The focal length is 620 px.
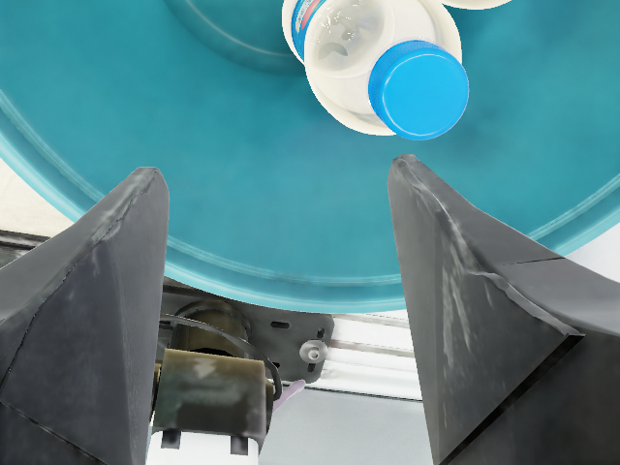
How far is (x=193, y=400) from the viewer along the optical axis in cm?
36.7

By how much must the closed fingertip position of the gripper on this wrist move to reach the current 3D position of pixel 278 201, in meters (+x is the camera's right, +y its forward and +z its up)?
(-0.005, 0.107, -0.006)

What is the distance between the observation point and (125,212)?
117 mm

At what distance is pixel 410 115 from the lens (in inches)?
7.83

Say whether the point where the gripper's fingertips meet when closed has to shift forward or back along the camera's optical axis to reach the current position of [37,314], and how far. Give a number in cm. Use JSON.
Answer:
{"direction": "back", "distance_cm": 6.0}

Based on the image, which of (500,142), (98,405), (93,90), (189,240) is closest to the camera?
(98,405)

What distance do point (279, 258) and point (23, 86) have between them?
93mm

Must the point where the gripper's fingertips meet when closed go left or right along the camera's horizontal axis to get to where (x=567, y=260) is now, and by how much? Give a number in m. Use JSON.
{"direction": "right", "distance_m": 0.044}

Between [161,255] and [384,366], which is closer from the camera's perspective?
[161,255]

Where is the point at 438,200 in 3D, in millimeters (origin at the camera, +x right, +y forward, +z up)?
(23, 113, 6)

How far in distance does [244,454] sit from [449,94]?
0.814ft

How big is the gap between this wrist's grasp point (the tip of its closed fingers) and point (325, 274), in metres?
0.073

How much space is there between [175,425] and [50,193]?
8.69 inches

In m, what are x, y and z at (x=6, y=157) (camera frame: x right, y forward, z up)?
(-0.081, 0.164, 0.020)

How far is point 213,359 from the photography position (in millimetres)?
396

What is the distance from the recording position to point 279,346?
1.690 ft

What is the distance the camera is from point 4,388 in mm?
71

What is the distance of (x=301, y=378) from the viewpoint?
1.742 feet

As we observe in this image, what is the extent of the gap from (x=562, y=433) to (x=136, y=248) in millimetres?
85

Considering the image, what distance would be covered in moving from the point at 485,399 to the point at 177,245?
12.5cm

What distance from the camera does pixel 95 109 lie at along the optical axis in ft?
0.706

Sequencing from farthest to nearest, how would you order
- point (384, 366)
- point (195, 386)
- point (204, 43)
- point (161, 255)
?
point (384, 366) > point (204, 43) > point (195, 386) > point (161, 255)

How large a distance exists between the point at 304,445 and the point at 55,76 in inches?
18.09

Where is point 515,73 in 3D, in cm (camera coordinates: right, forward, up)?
(9.3, 27.7, 7.2)

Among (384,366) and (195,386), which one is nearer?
(195,386)

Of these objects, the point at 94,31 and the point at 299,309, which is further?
the point at 94,31

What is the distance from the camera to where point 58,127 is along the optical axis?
186mm
